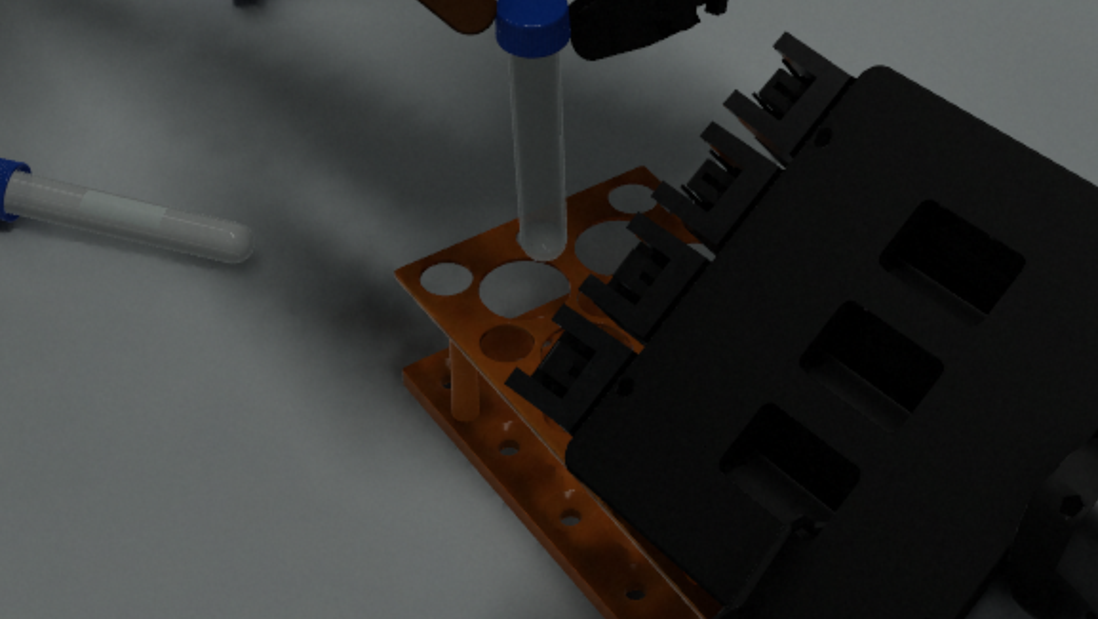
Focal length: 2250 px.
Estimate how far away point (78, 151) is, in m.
0.85
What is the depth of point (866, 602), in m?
0.48
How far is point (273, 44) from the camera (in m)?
0.91
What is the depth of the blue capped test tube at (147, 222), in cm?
81.2
